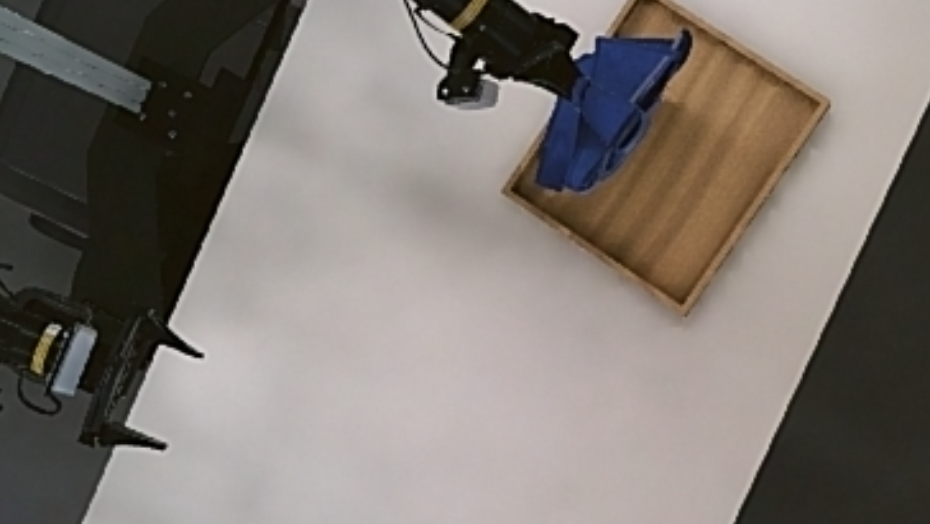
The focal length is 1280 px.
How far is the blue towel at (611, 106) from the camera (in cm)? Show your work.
Real size ≈ 8.6 cm
Edges: (575, 86), (648, 127)
Apparent size = √((648 − 575)² + (127 − 86)²) = 84 px
Distance = focal length × real size ÷ apparent size = 1280 × 8.6 ÷ 84 = 131.0 cm
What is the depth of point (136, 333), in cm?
139.6
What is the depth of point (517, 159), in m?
1.522
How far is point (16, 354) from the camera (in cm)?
137.5
